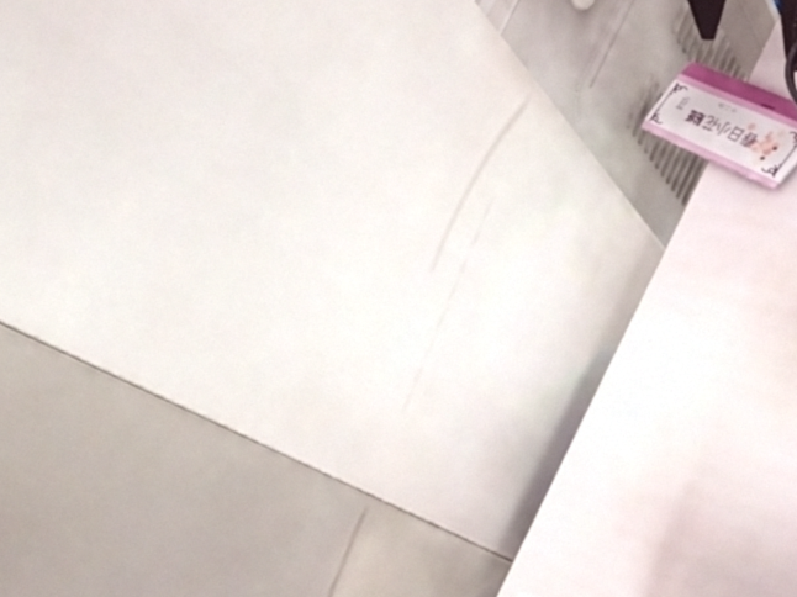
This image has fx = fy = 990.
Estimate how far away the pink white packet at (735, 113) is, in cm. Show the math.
Physical span: about 6.6 cm
Opposite edges: (714, 161), (749, 84)
Span in the image = sqrt((749 - 714)^2 + (161 - 84)^2) = 85 px
Distance = focal length * physical span / span in the image = 990 * 6.6 / 85 = 76.9 cm
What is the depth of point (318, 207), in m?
0.531
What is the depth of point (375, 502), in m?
0.633
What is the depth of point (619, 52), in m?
0.791
